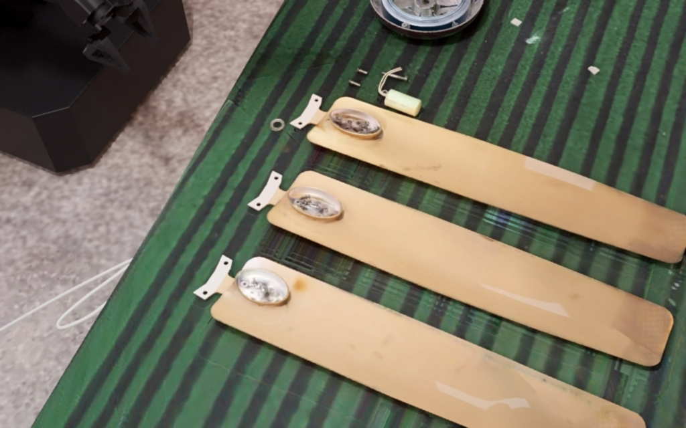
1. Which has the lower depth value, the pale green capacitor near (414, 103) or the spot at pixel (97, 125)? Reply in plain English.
Of the pale green capacitor near (414, 103) and the spot at pixel (97, 125), the shallower in depth is the pale green capacitor near (414, 103).
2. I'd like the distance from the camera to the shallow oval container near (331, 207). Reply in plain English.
Seen from the camera, the shallow oval container near (331, 207) lies at a depth of 4.5 ft.
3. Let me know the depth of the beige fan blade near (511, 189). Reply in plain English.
In camera coordinates, the beige fan blade near (511, 189) has a depth of 4.5 ft.
